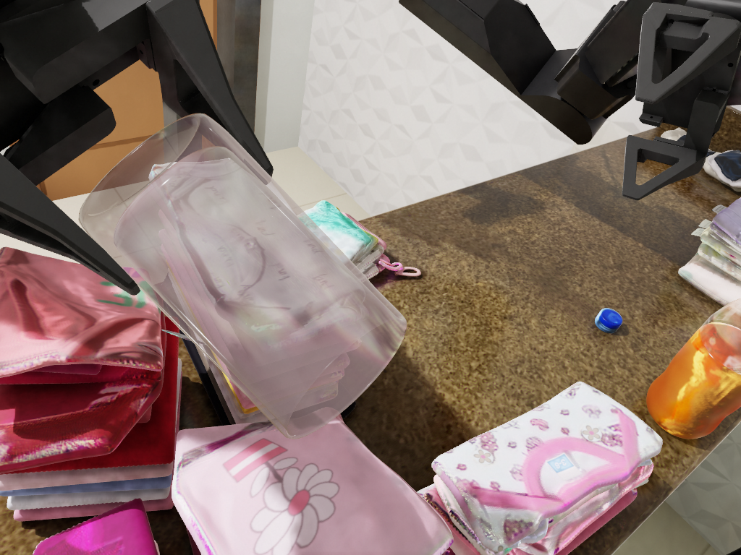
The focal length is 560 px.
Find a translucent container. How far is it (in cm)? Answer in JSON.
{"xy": [276, 339], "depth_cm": 21.2}
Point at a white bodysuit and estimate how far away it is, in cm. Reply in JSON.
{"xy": [524, 473], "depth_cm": 47.1}
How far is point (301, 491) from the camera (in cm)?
37.9
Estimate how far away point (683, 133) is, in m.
1.279
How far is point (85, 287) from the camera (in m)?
0.452
